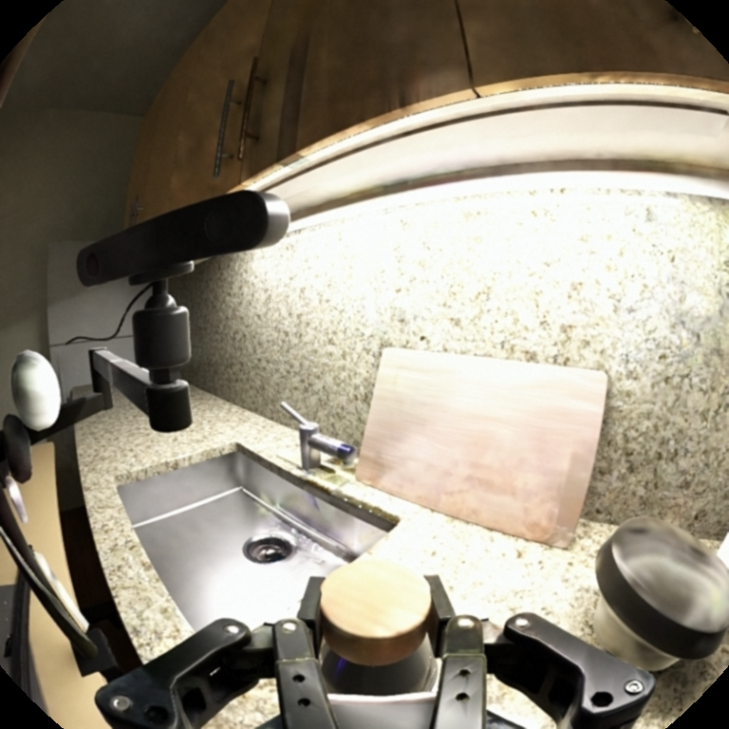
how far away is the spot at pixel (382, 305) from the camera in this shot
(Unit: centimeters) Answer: Approximately 70.9cm.
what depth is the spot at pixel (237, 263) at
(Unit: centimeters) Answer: Its depth is about 108.0cm.
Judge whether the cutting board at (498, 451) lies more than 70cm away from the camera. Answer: no
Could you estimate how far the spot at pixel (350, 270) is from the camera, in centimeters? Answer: Roughly 75.2cm.
